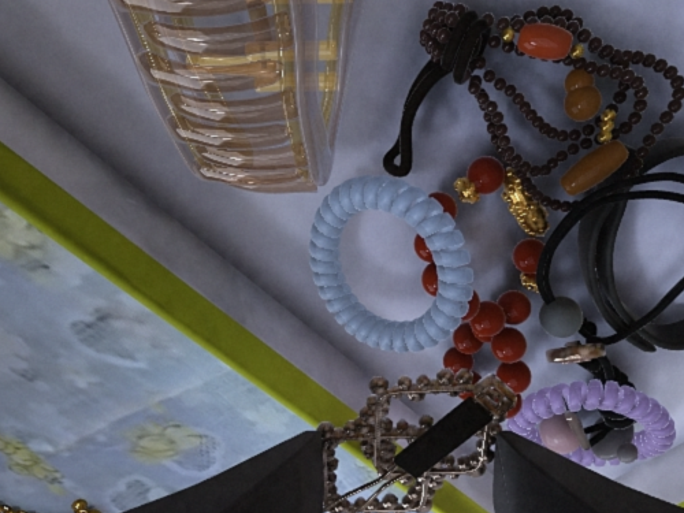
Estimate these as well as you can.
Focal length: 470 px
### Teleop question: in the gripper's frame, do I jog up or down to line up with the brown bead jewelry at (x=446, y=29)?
For pointing at the brown bead jewelry at (x=446, y=29), the required vertical shift in the gripper frame is up.

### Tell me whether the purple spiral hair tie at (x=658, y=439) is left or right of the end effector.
Right.

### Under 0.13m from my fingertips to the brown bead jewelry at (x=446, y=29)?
yes

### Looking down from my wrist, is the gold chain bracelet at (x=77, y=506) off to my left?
yes

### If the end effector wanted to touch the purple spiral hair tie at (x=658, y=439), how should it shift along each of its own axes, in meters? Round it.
Measured from the fingertips in the gripper frame, the purple spiral hair tie at (x=658, y=439) lies 0.08m to the right, 0.04m down and 0.06m forward.

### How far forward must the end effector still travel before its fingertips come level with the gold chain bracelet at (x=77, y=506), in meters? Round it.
0.11m.

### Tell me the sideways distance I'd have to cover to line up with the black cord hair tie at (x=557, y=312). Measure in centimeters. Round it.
For the black cord hair tie at (x=557, y=312): 4cm to the right.

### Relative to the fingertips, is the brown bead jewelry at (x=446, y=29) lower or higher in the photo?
In the photo, the brown bead jewelry at (x=446, y=29) appears higher than the fingertips.

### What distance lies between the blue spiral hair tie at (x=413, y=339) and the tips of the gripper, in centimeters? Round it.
Looks like 5cm.

